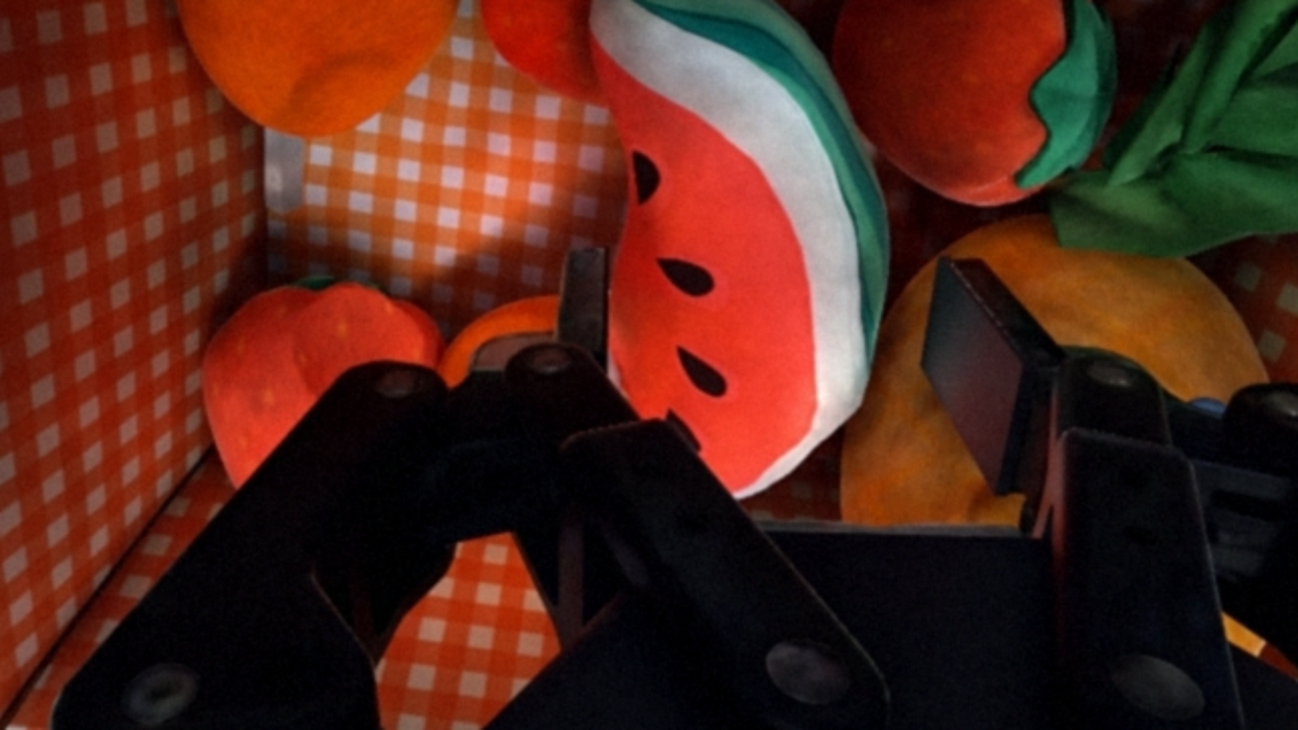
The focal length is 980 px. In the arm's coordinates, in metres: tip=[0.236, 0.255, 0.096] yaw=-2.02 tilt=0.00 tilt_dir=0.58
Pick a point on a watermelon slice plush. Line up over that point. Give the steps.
Watermelon slice plush: pixel (748, 309)
Spot straight below the gripper: (760, 285)
Offset right in the image ≈ -0.001 m
Offset up in the image ≈ -0.006 m
Image right, in the arm's axes = (cos(yaw), sin(yaw)) = (cos(-2.02), sin(-2.02)) = (-0.434, -0.901)
Image up, in the arm's axes = (-sin(yaw), cos(yaw)) = (0.901, -0.434)
Move = offset right × image right + offset up × image up = -0.001 × (-0.434, -0.901) + (-0.006) × (0.901, -0.434) = (-0.005, 0.004) m
New position = tip + move = (0.236, 0.255) + (-0.005, 0.004) = (0.231, 0.259) m
Distance to move = √((-0.005)² + 0.004²) = 0.006 m
Lined up before the move (within 0.02 m)? 0.006 < 0.02, so yes
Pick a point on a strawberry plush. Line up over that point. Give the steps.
Strawberry plush: pixel (946, 49)
Spot straight below the gripper: (760, 285)
Offset right in the image ≈ 0.030 m
Offset up in the image ≈ 0.040 m
Image right, in the arm's axes = (cos(yaw), sin(yaw)) = (cos(-2.02), sin(-2.02)) = (-0.434, -0.901)
Image up, in the arm's axes = (-sin(yaw), cos(yaw)) = (0.901, -0.434)
Move = offset right × image right + offset up × image up = 0.030 × (-0.434, -0.901) + 0.040 × (0.901, -0.434) = (0.023, -0.044) m
New position = tip + move = (0.236, 0.255) + (0.023, -0.044) = (0.259, 0.211) m
Distance to move = √(0.023² + (-0.044)²) = 0.050 m
Lined up before the move (within 0.02 m)? 0.050 ≥ 0.02, so no
